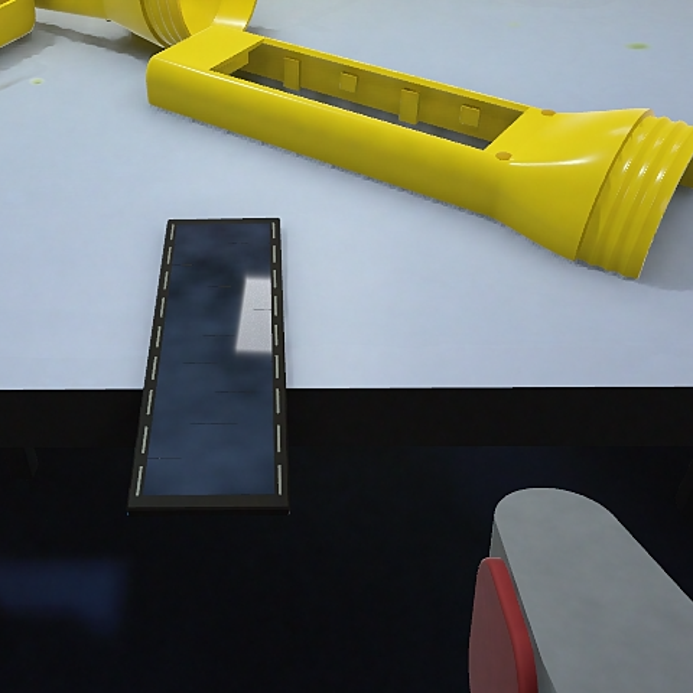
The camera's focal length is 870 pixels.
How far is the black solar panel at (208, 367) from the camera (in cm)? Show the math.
True span ≈ 3.0 cm
Edge pixels: (146, 367), (285, 367)
Span in the image = 285 - 146 = 139 px
Depth = focal length * true span / span in the image = 870 * 3.0 / 139 = 18.8 cm
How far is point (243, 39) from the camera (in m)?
0.285
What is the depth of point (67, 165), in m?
0.257
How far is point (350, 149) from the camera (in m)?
0.245
